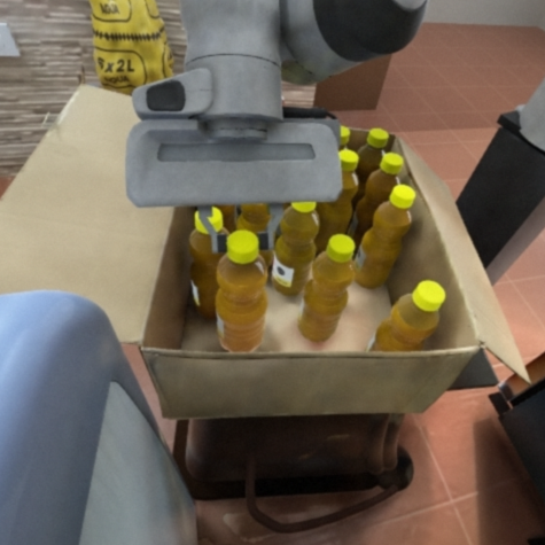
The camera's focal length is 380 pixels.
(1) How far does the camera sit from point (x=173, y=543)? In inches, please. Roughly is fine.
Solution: The camera is 17 in from point (x=173, y=543).
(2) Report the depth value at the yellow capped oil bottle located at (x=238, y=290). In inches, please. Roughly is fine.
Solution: It's roughly 16 in from the lens.
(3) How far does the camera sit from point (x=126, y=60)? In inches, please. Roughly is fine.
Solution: Somewhere near 40 in.
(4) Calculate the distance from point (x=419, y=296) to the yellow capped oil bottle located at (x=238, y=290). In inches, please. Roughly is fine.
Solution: Approximately 8 in.
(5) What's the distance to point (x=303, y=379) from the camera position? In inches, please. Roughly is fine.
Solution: It's roughly 16 in from the lens.
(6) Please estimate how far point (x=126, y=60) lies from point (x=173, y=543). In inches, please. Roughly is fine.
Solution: They're about 42 in apart.
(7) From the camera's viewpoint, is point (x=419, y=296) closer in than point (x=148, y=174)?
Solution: No.
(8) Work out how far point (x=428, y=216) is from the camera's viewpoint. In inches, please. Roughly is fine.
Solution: 20 in or so.
